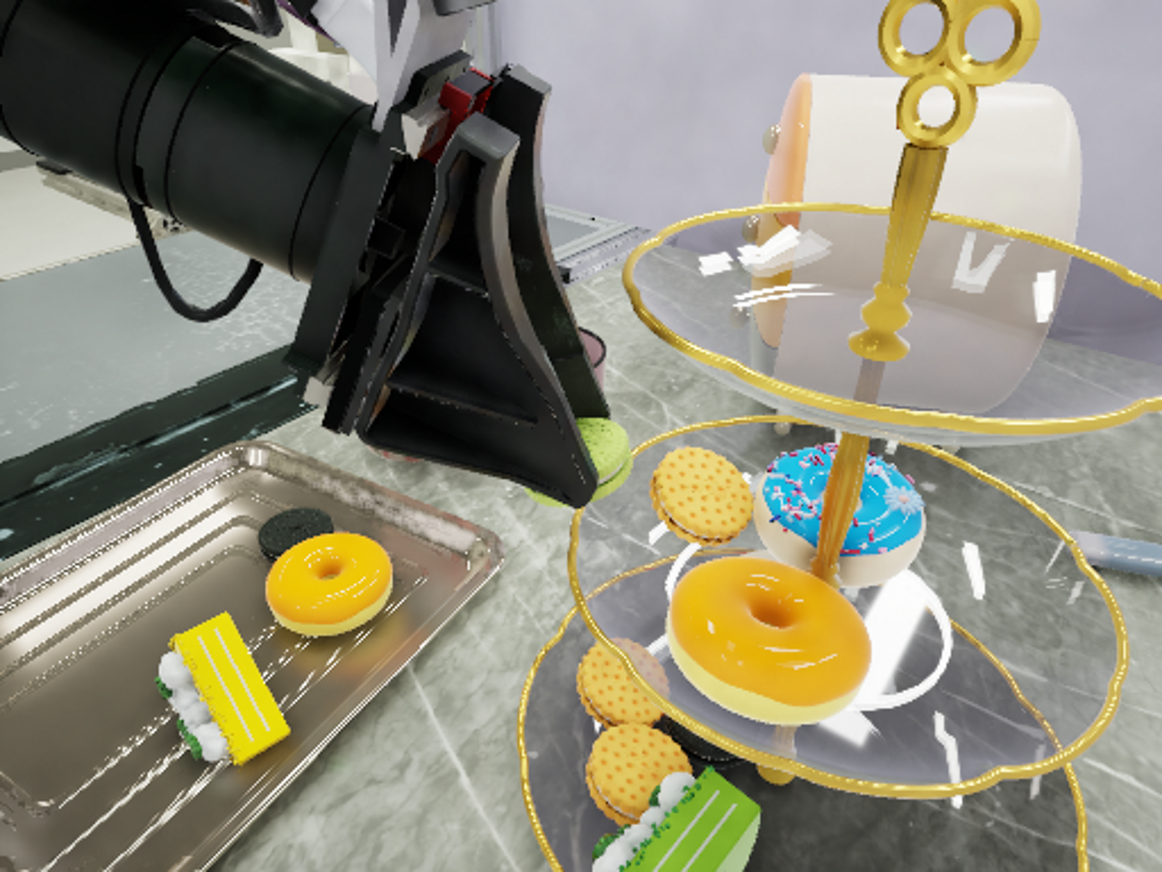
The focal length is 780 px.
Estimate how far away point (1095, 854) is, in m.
0.340
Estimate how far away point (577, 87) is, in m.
1.028
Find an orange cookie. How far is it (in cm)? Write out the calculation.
Location: (693, 489)
Opposite edges: (663, 459), (739, 535)
Apparent size = sqrt((739 - 663)^2 + (535 - 459)^2) = 107 px
True size: about 4.6 cm
Distance from the camera = focal length * true size / apparent size = 780 * 4.6 / 107 = 33.5 cm
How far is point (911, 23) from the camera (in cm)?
76.1
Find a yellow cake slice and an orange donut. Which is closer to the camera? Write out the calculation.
Yellow cake slice: pixel (214, 693), depth: about 37.2 cm
Orange donut: pixel (800, 668), depth: about 24.1 cm
Comparison: 24.1 < 37.2
Closer: orange donut
